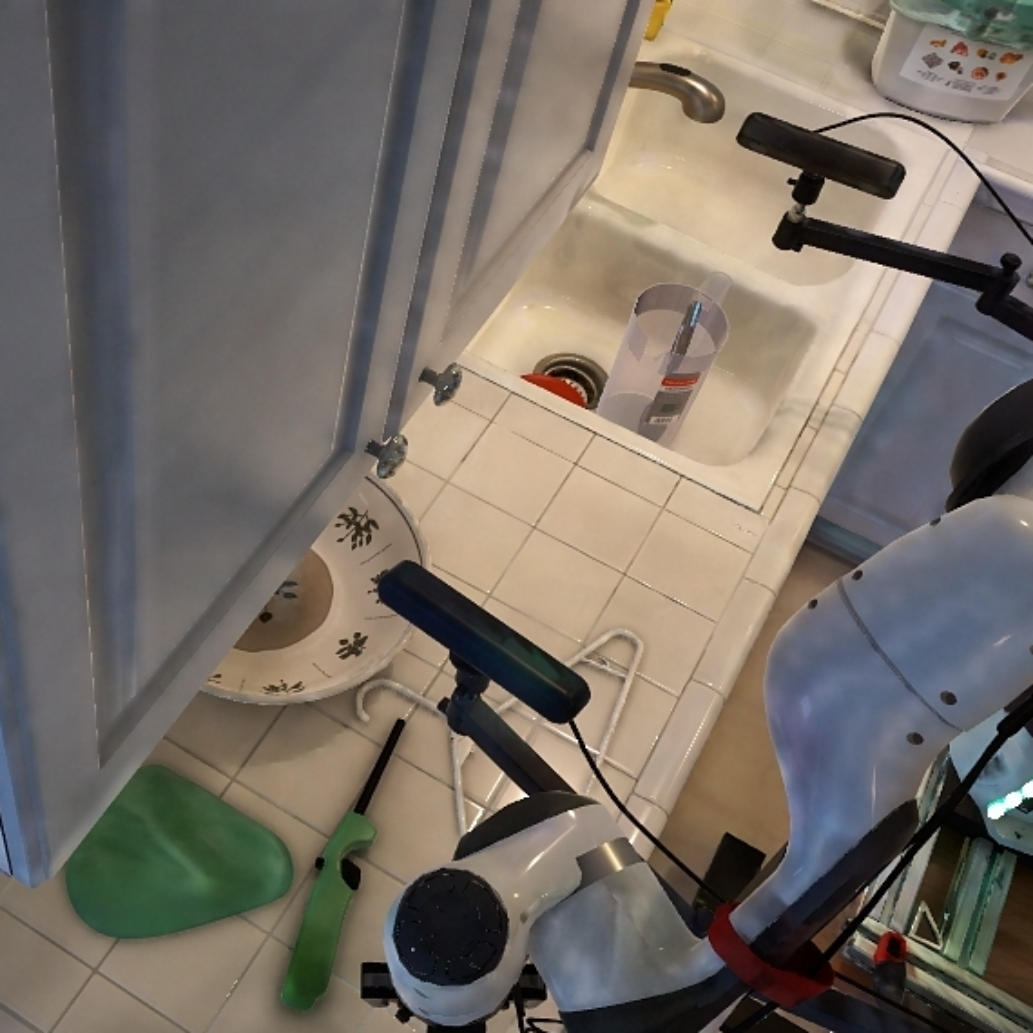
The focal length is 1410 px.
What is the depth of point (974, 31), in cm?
196.3
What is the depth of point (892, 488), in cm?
254.4
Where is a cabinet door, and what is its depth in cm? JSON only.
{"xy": [115, 337], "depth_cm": 53.7}
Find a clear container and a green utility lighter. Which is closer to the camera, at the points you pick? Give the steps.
Clear container: pixel (649, 377), depth ≈ 180.8 cm
Green utility lighter: pixel (334, 903), depth ≈ 127.7 cm
Depths: 127.7 < 180.8
Answer: green utility lighter
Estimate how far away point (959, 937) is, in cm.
124.9
